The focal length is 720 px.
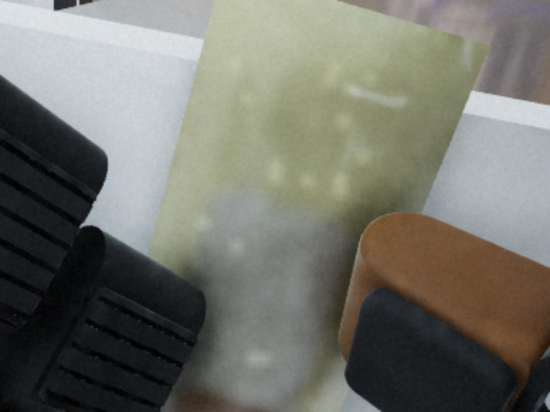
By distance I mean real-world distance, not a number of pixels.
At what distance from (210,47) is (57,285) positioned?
44mm

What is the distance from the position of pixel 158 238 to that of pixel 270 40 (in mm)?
40

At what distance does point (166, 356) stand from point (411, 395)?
0.036m

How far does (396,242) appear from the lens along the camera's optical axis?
0.103m

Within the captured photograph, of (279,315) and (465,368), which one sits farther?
(279,315)

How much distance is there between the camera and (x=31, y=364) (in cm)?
9.8

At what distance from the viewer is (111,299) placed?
0.323 feet

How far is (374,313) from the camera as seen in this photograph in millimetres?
98

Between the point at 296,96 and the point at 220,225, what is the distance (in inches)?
0.93

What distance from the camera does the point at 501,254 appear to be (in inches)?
4.06

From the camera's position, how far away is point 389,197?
0.373ft

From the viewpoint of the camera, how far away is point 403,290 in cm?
9.8

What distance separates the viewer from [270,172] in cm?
11.2

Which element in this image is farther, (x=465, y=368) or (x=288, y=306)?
(x=288, y=306)

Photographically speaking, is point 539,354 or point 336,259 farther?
point 336,259

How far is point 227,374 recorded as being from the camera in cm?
12.0

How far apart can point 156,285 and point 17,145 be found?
0.033 meters

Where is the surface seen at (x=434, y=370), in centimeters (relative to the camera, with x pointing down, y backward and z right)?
(2.1, -9.6, 2.1)

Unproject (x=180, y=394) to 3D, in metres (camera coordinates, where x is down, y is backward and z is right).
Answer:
(0.032, -0.123, -0.016)

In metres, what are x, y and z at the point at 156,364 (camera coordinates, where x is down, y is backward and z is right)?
(0.024, -0.107, -0.018)
